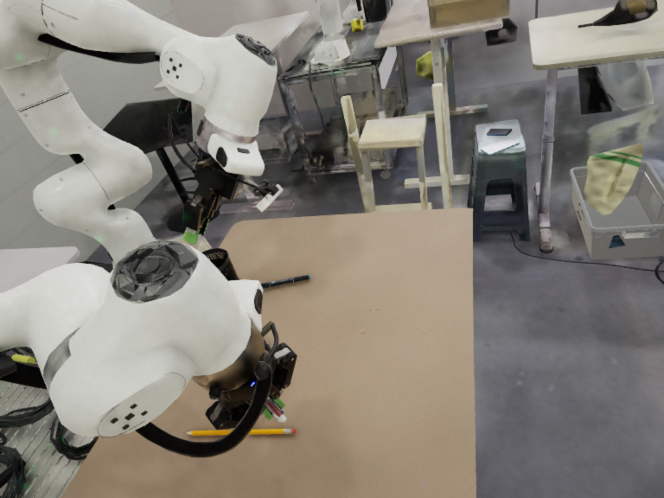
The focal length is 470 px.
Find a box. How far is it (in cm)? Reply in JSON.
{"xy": [600, 230], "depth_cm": 194.7}
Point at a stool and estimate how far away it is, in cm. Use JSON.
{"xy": [507, 166], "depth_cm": 209.5}
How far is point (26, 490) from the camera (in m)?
0.894
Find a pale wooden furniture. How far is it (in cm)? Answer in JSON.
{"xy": [385, 134], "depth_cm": 194.1}
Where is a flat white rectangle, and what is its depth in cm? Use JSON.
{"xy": [513, 143], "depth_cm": 206.2}
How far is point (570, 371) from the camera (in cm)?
167.6
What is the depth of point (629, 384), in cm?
159.0
